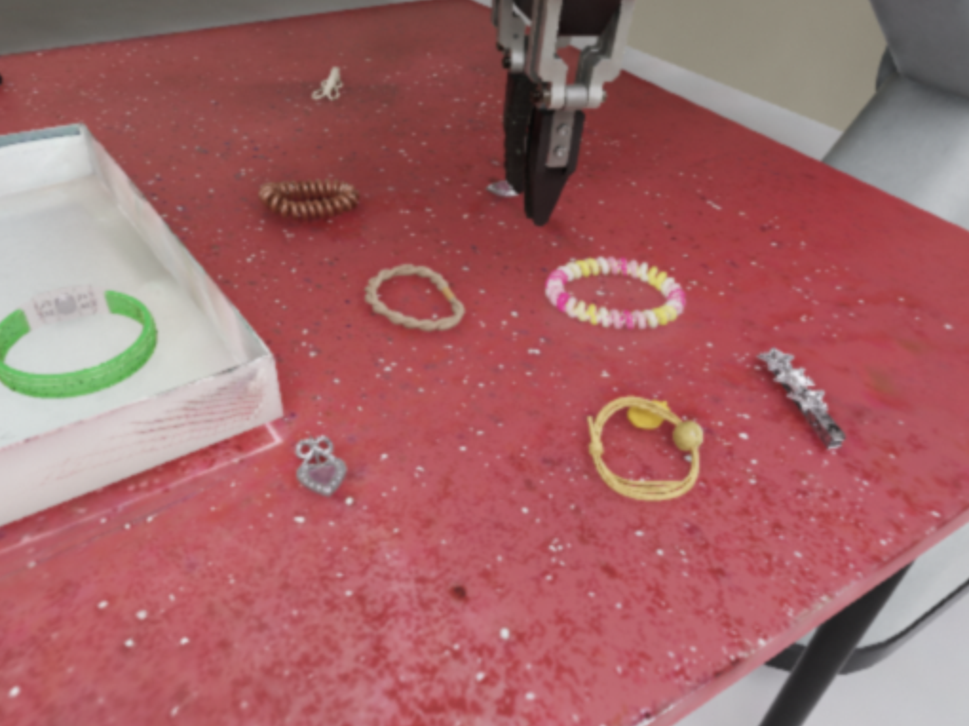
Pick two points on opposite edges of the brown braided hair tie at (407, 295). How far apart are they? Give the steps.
Real size ≈ 5.4 cm
Endpoints: (364, 291), (461, 302)
Size in pixels = sqrt((461 - 364)^2 + (302 - 291)^2) = 98 px
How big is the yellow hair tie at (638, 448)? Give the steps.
Real size ≈ 4.8 cm
Endpoints: (589, 448), (696, 448)
Size in pixels = 696 - 589 = 107 px
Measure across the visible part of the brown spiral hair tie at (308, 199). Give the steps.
Real size ≈ 6.4 cm
Endpoints: (262, 203), (360, 196)
Size in pixels = sqrt((360 - 262)^2 + (203 - 196)^2) = 98 px
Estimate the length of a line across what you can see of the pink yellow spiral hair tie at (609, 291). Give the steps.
Real size ≈ 7.8 cm
Endpoints: (545, 281), (685, 304)
Size in pixels = sqrt((685 - 545)^2 + (304 - 281)^2) = 142 px
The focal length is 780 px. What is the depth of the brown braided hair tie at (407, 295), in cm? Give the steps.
Distance = focal length * real size / size in pixels = 780 * 5.4 / 98 = 43.0 cm
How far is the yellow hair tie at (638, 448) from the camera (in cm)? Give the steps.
Distance = focal length * real size / size in pixels = 780 * 4.8 / 107 = 35.0 cm
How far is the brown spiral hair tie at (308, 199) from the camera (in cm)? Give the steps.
Distance = focal length * real size / size in pixels = 780 * 6.4 / 98 = 50.9 cm
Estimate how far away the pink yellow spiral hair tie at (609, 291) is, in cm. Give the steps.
Distance = focal length * real size / size in pixels = 780 * 7.8 / 142 = 42.8 cm
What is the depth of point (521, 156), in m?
0.40
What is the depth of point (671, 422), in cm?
35.5
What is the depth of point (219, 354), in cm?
39.1
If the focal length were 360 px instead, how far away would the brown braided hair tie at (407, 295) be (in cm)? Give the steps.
Distance = focal length * real size / size in pixels = 360 * 5.4 / 98 = 19.8 cm
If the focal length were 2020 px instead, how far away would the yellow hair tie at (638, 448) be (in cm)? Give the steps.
Distance = focal length * real size / size in pixels = 2020 * 4.8 / 107 = 90.6 cm
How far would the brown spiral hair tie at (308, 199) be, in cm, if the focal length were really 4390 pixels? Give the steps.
Distance = focal length * real size / size in pixels = 4390 * 6.4 / 98 = 286.7 cm
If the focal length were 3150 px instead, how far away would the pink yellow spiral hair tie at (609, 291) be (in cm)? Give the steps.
Distance = focal length * real size / size in pixels = 3150 * 7.8 / 142 = 173.0 cm
